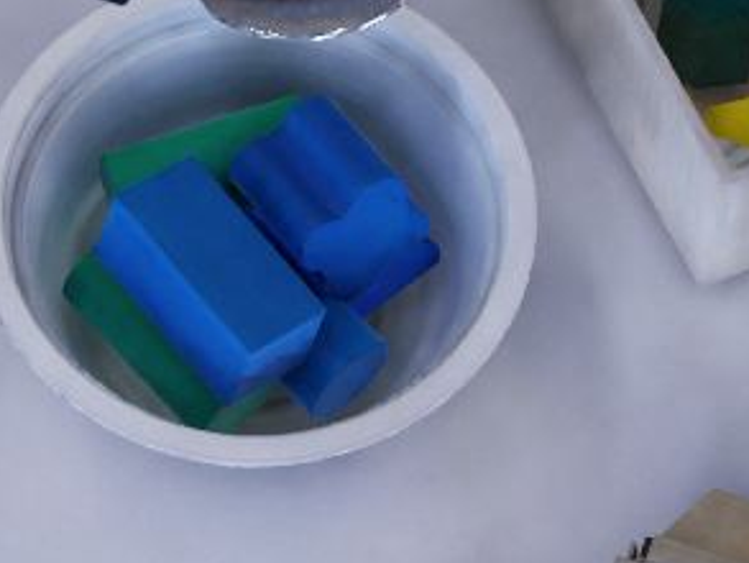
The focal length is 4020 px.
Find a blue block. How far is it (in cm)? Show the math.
Pixel: (193, 254)
Edge pixels: (130, 187), (287, 371)
Size in pixels = sqrt((287 - 130)**2 + (371 - 187)**2) = 242 px
True size ~ 6.6 cm
Distance from the camera = focal length * true size / size in pixels = 4020 * 6.6 / 242 = 109.6 cm
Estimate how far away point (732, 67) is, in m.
1.20
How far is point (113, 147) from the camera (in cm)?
116.3
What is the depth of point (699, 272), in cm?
117.3
